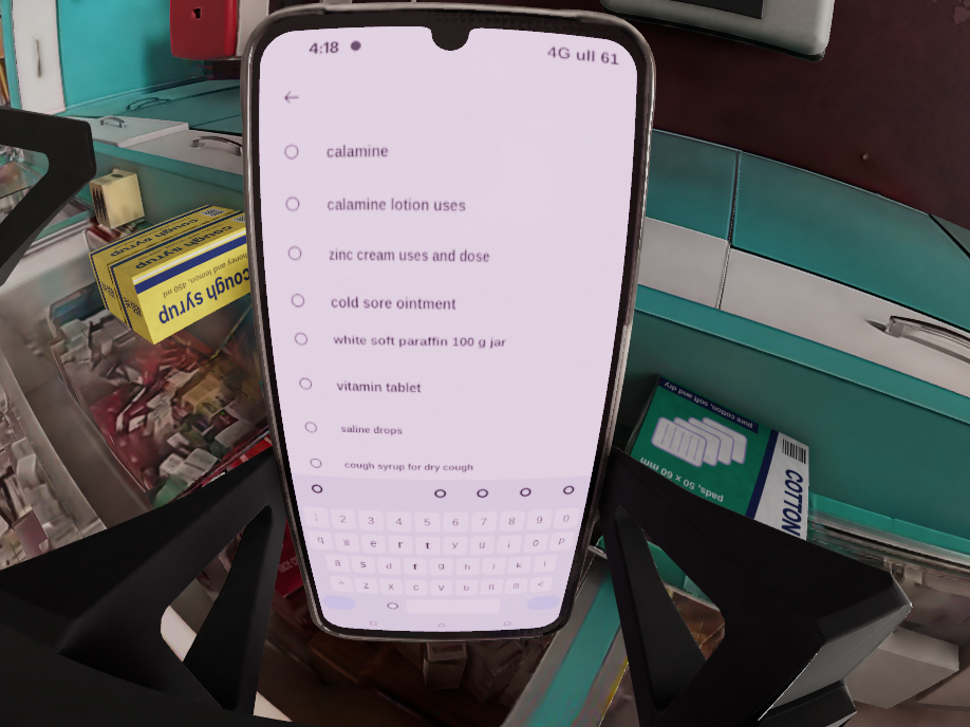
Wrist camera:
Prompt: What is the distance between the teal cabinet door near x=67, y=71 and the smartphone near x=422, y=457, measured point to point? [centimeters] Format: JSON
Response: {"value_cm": 199.8}

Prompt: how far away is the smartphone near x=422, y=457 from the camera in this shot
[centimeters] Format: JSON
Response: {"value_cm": 10.4}

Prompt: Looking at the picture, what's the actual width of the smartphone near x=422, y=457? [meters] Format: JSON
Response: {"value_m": 0.076}

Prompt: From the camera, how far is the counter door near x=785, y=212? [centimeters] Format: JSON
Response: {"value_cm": 59.8}

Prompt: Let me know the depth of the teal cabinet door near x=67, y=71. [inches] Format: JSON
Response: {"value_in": 49.5}

